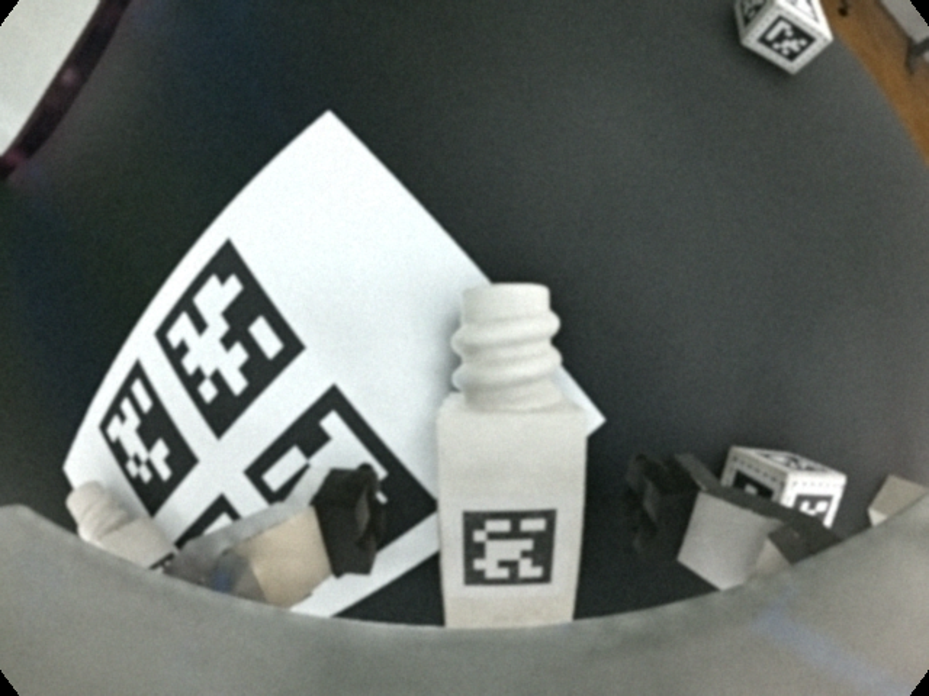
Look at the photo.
the spot at pixel x=296, y=380 vertical misalignment, end effector frame: 16 mm up
remaining end effector advance to the spot at pixel x=259, y=380: 28 mm
the spot at pixel x=590, y=445 distance from fingertips: 34 mm
